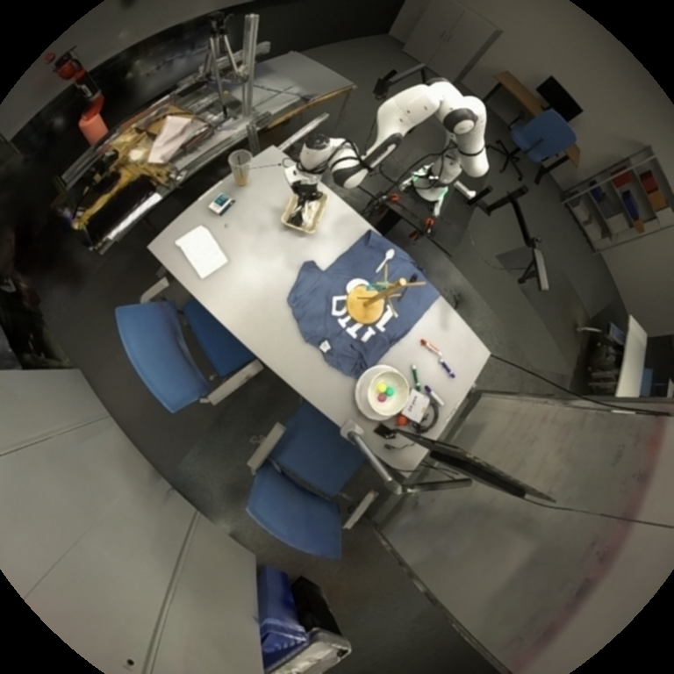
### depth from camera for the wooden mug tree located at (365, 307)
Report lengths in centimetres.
Its depth is about 115.1 centimetres.

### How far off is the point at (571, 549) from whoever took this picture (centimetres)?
Approximately 62.3 centimetres.

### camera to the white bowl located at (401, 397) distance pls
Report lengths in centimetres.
The camera is 112.3 centimetres from the white bowl located at (401, 397).

